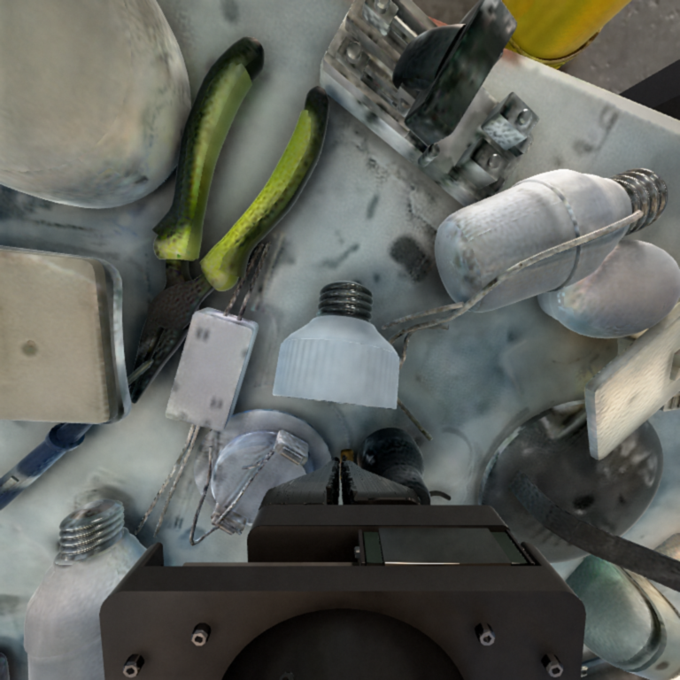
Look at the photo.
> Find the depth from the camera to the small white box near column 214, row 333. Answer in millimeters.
132 millimeters or so.
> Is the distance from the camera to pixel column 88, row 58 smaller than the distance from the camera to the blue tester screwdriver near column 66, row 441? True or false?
True
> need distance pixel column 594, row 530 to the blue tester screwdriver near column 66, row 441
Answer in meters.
roughly 0.267 meters
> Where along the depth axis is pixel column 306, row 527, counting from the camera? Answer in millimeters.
The depth is 75 millimeters.
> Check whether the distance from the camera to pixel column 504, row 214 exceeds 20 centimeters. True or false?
False
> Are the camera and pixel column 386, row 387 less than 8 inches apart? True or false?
True
